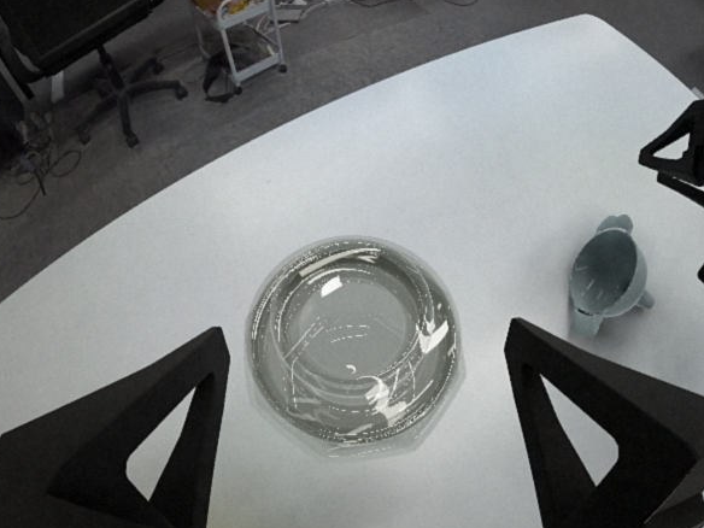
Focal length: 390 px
Input: What is the depth value of the clear jar lid located at (387, 310) (centimetres)? Answer in a sentence.
Output: The clear jar lid located at (387, 310) sits about 13.9 centimeters away.
Input: What's the camera depth reading for the blue-grey plastic funnel located at (597, 271) (centimetres)? Tell me briefly.
Output: Somewhere near 32.4 centimeters.
Input: Not the pixel distance, the real one: how far is the clear jar lid located at (387, 310) from the blue-grey plastic funnel located at (597, 271) (centimetres)? Tell me briefly.
Output: Best guess: 28.9 centimeters.
Input: Depth of pixel (110, 369) from the viewer (centimetres)? Answer in a sentence.
Output: The depth is 30.0 centimeters.
Input: I need to know: is pixel (471, 432) nearer the camera than pixel (176, 470) is? Yes or no?
Output: no
Input: What's the distance from my viewpoint to pixel (174, 327) (centimetres)? Tell me briefly.
Output: Close to 31.8 centimeters.
Input: how far away is pixel (471, 432) from pixel (174, 327)
Use centimetres. Tell me briefly.
Output: approx 26.4 centimeters
Input: Give me the range from the camera to pixel (142, 477). Use centimetres. Tell me briefly.
Output: Around 26.1 centimeters.
